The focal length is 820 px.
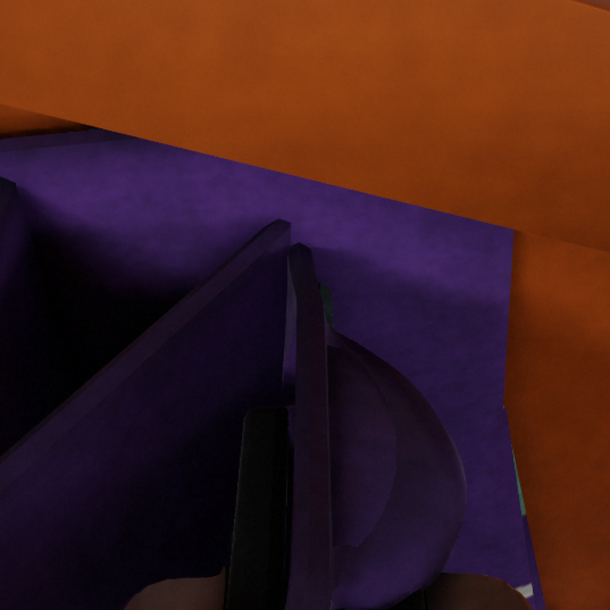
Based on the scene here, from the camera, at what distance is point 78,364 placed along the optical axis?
151mm

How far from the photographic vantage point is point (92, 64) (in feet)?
0.236

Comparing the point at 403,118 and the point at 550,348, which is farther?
the point at 550,348

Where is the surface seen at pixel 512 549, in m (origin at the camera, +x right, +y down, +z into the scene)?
(0.048, 0.056, 0.187)

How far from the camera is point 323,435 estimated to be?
0.317ft

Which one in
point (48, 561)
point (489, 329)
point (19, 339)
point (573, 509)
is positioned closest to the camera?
point (48, 561)

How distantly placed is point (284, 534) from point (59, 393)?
0.213 ft

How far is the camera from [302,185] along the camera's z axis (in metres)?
0.130

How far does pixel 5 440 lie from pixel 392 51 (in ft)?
0.265

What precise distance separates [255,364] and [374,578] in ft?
0.187

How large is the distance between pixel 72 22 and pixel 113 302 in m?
0.078

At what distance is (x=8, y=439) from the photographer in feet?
0.392

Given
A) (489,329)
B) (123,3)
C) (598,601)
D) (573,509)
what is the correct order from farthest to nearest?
1. (598,601)
2. (573,509)
3. (489,329)
4. (123,3)

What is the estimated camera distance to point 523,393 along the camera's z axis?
0.168 m

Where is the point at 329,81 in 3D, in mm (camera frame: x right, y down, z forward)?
(2, -20, 73)

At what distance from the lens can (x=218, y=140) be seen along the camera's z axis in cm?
7.6

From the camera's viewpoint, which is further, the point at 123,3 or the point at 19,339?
the point at 19,339

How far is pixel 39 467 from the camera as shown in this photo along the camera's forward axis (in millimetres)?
94

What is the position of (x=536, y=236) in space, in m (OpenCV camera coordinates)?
(0.041, -0.012, 0.146)

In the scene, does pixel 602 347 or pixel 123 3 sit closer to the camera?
pixel 123 3

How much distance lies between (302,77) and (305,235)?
6.3 centimetres

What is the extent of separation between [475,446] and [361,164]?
0.335 feet

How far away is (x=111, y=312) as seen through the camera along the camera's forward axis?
144 mm
